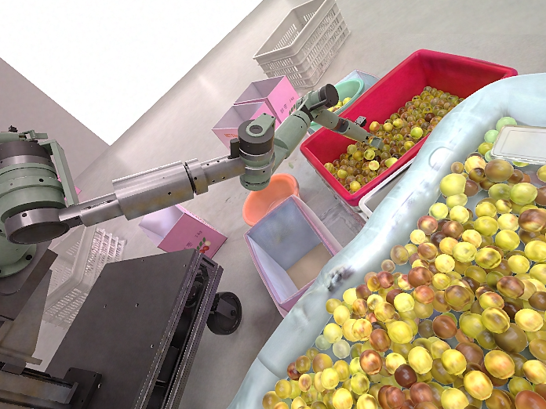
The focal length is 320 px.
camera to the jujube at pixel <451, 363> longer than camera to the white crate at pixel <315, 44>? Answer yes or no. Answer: no
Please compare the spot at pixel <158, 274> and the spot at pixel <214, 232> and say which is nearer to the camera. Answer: The spot at pixel <158, 274>, it seems.
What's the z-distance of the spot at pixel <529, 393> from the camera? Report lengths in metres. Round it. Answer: Looks like 0.39 m.
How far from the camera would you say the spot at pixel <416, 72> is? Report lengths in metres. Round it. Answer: I'd estimate 1.11 m.
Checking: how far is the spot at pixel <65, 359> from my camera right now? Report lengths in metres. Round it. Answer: That's 1.02 m.
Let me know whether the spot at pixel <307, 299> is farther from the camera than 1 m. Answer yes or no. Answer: no
